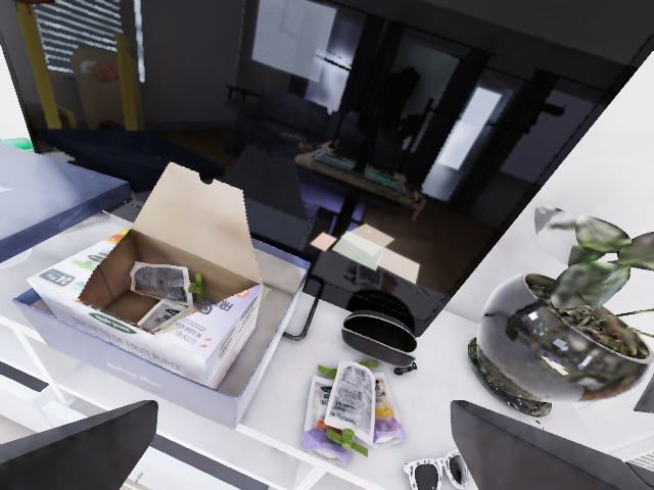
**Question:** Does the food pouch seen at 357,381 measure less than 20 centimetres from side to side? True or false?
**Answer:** True.

